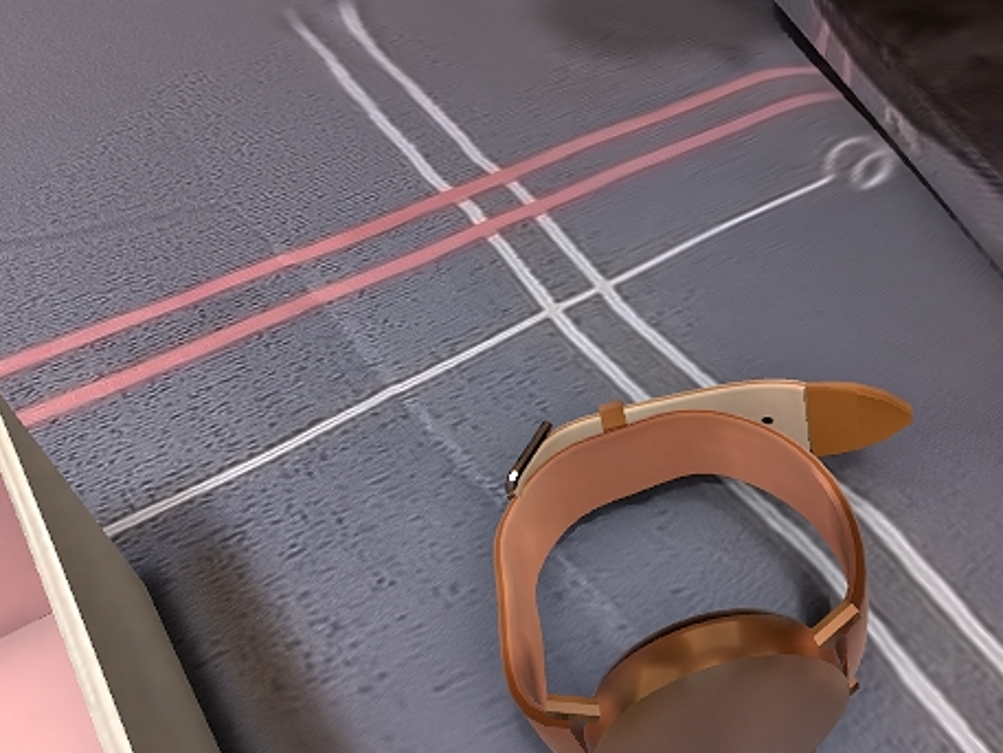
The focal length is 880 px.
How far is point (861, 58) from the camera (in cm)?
24.7
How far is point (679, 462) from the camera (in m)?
0.15
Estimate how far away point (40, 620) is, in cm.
13.5
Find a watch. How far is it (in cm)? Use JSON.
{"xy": [701, 707], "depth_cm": 10.9}
